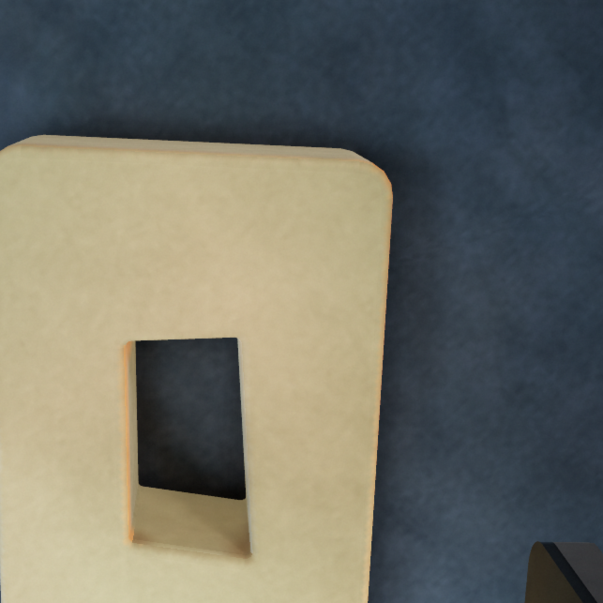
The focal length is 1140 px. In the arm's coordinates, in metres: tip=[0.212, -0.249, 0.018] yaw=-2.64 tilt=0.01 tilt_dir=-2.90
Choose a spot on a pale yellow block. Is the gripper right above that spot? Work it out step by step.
Pale yellow block: pixel (75, 245)
Going straight down, the gripper lands at: (198, 413)
Gap right in the image ~ -0.021 m
Gap up in the image ~ 0.038 m
Image right, in the arm's axes = (cos(yaw), sin(yaw)) = (cos(-2.64), sin(-2.64)) = (-0.877, -0.481)
Image up, in the arm's axes = (-sin(yaw), cos(yaw)) = (0.481, -0.877)
Move = gap right * image right + gap up * image up = -0.021 * (-0.877, -0.481) + 0.038 * (0.481, -0.877) = (0.037, -0.023) m
New position = tip + move = (0.212, -0.249) + (0.037, -0.023) = (0.249, -0.272) m
Distance to move = sqrt(0.037**2 + (-0.023)**2) = 0.044 m
Lined up (within 0.02 m)? 0.044 >= 0.02, so no
